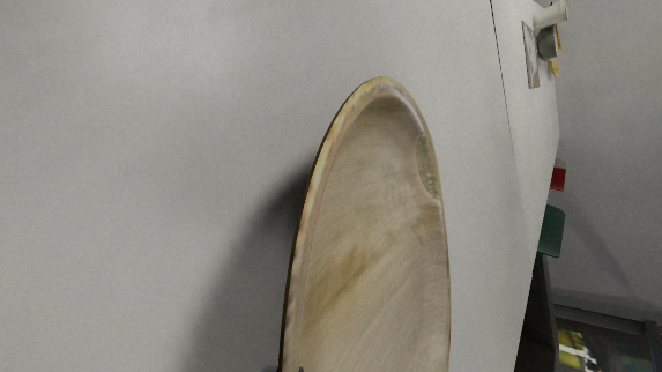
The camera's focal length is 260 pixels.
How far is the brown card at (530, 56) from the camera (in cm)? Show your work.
Real size ≈ 21.0 cm
Endpoints: (527, 25), (534, 87)
Size in pixels = √((534 - 527)² + (87 - 25)²) = 62 px
Distance from the camera = focal length · real size / size in pixels = 260 · 21.0 / 62 = 88.1 cm
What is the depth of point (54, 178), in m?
0.086
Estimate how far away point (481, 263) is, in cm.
39.2
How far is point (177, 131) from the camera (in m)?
0.112
